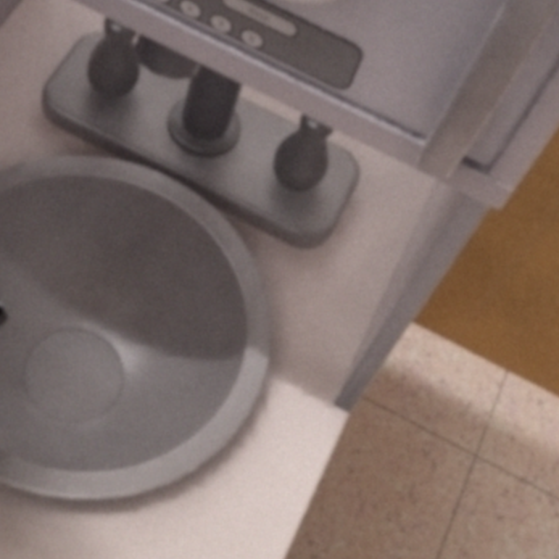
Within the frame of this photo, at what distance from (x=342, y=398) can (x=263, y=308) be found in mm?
54

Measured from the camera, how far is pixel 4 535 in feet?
1.69

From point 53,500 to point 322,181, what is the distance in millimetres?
206

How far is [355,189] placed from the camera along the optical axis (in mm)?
626

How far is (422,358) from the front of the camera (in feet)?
3.70

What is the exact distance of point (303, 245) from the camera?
609 mm

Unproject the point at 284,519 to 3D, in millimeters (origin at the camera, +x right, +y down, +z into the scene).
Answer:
(2, 103, 547)

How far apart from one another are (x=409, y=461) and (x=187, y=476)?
1.824 feet

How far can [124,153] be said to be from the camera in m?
0.61

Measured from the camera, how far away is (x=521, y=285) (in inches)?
40.64

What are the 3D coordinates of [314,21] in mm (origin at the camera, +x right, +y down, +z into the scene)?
(10, -76, 360)

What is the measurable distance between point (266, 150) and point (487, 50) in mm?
327

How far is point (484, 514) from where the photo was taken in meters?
1.07

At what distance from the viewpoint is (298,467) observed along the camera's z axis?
560 mm

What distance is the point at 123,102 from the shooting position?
24.29 inches

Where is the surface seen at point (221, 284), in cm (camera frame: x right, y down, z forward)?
(-2.8, 0.2, 59.5)
